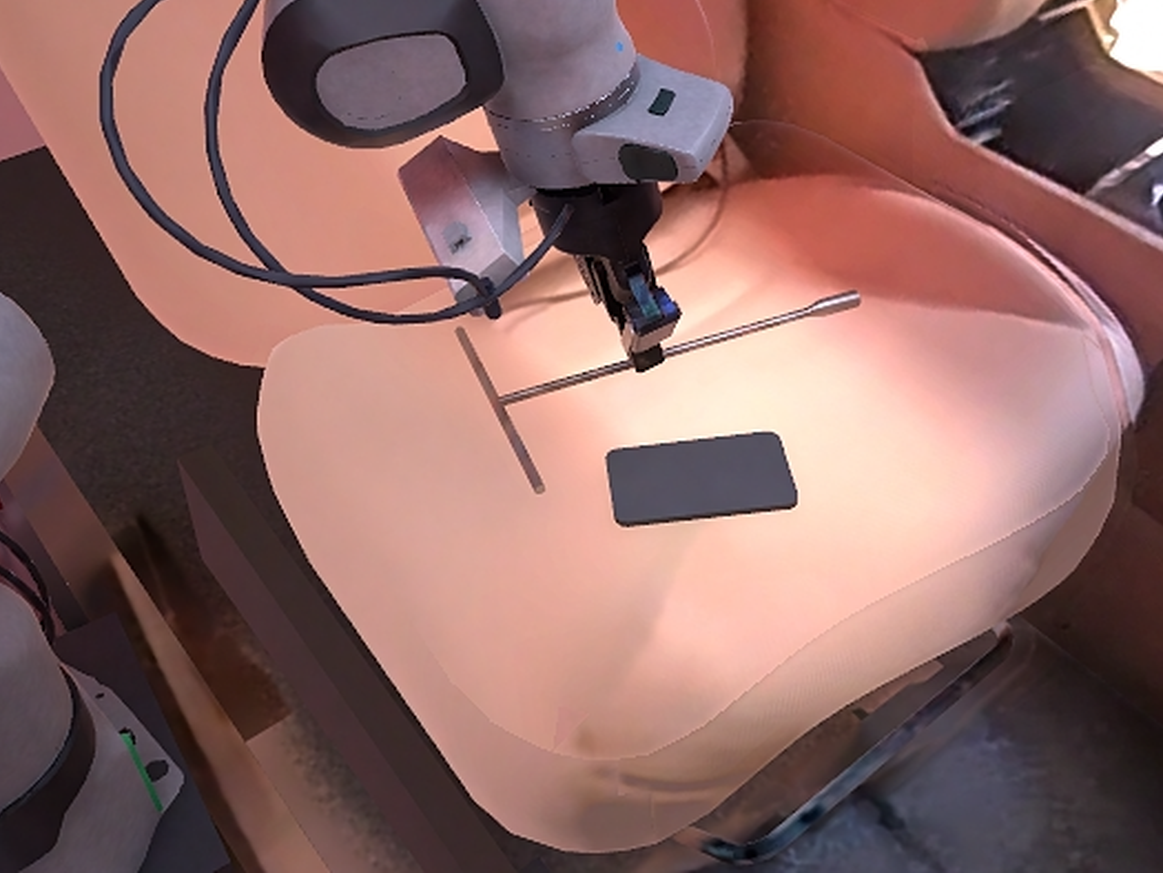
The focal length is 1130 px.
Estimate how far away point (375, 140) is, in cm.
55.3
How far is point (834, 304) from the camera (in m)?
0.803
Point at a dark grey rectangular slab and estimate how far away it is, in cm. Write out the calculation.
Pixel: (656, 470)
Opposite edges: (609, 489), (790, 468)
Span in the image = √((790 − 609)² + (489 − 468)²) = 182 px
Real span ≈ 12.1 cm
Depth = focal length × real span ÷ span in the image = 1130 × 12.1 ÷ 182 = 75.1 cm
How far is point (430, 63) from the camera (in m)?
0.529
